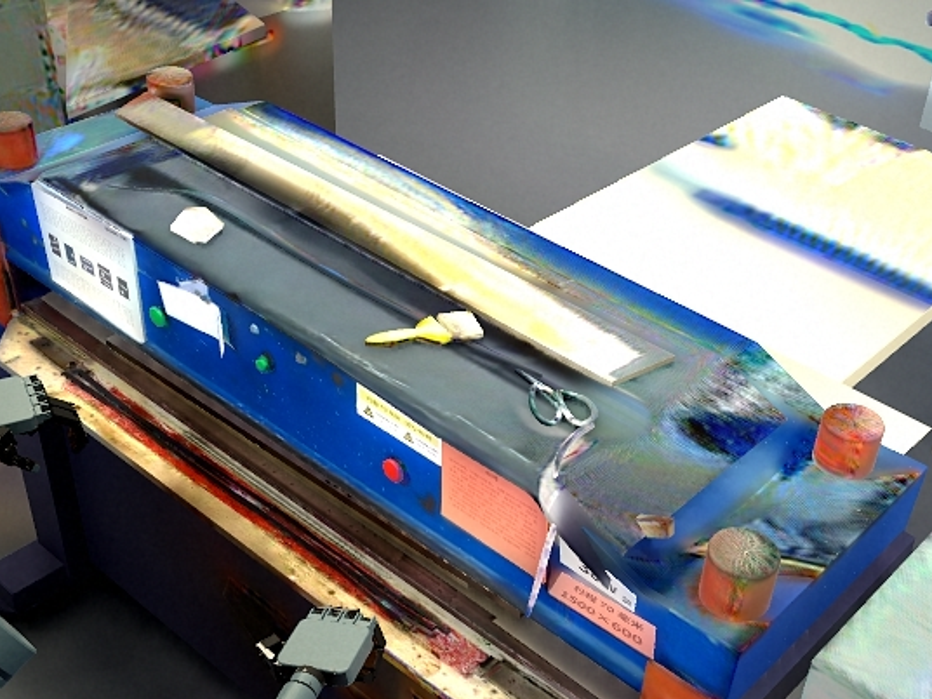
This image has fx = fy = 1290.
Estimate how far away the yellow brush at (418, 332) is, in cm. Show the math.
Actual size ≈ 17.5 cm
Endpoints: (365, 343), (478, 322)
Size in pixels = sqrt((478 - 365)^2 + (343 - 322)^2) = 115 px
Distance = focal length * actual size / size in pixels = 1290 * 17.5 / 115 = 196.3 cm
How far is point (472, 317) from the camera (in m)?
1.97
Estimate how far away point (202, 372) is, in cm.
216.7
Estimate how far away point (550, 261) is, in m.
2.14
